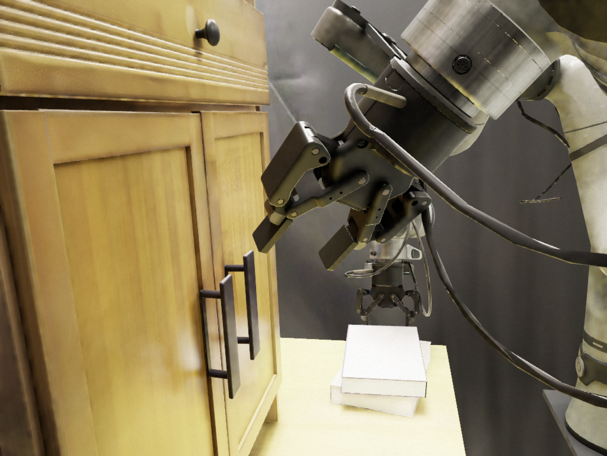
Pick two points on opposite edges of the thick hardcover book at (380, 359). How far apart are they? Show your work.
Real size ≈ 15.9 cm
Edges: (343, 358), (423, 362)
Apparent size = √((423 − 343)² + (362 − 358)²) = 80 px
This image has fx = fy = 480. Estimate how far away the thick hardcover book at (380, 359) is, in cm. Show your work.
Depth = focal length × real size / apparent size = 480 × 15.9 / 80 = 95.4 cm
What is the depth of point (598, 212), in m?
0.72
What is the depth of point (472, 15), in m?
0.28
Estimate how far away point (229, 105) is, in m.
0.66
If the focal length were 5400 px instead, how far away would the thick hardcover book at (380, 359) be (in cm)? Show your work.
Depth = focal length × real size / apparent size = 5400 × 15.9 / 80 = 1073.2 cm
